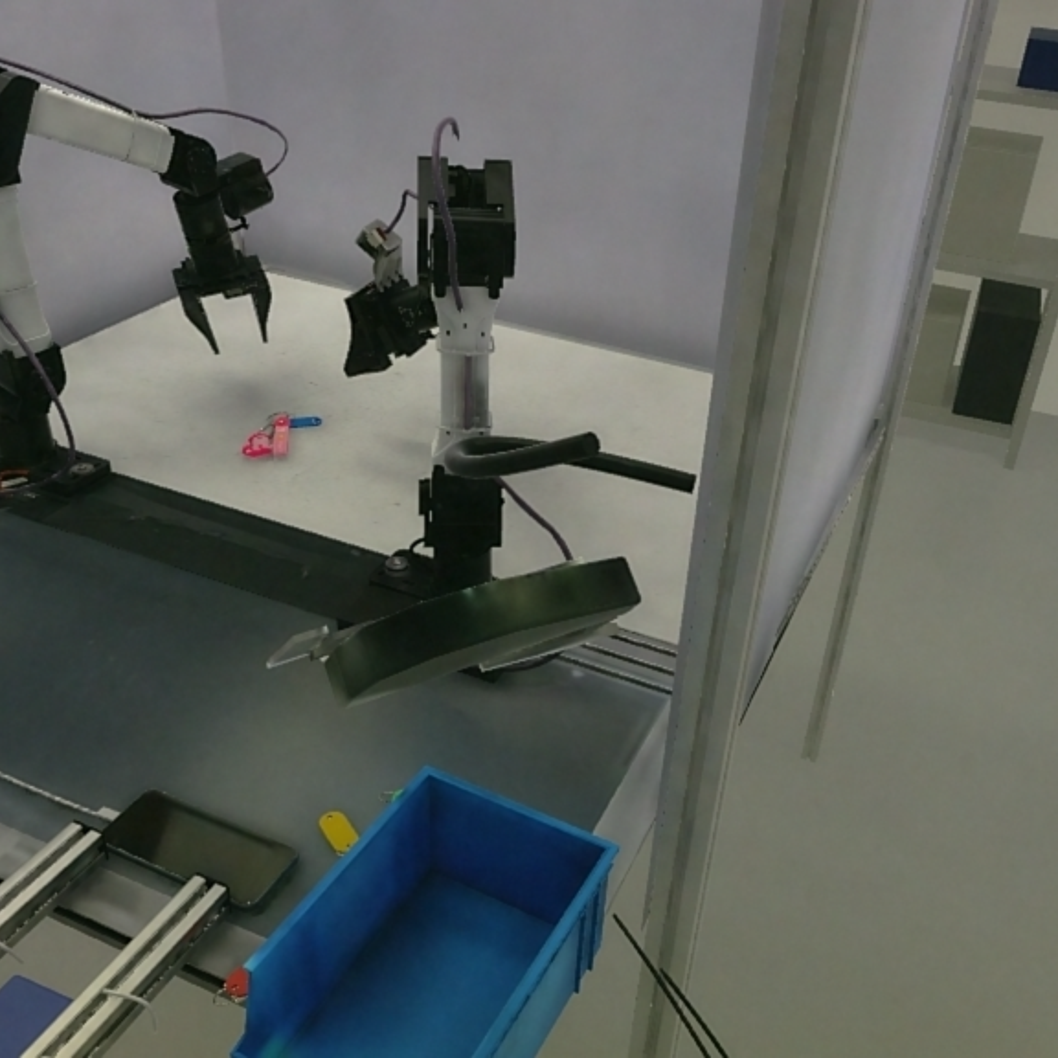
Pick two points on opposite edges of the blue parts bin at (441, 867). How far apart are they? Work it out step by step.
Actual size ≈ 20.0 cm
Edges: (303, 900), (563, 1008)
Size in the image = √((563 − 303)² + (1008 − 900)²) = 282 px
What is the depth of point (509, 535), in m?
1.376
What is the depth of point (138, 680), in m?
1.103
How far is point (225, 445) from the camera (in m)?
1.519
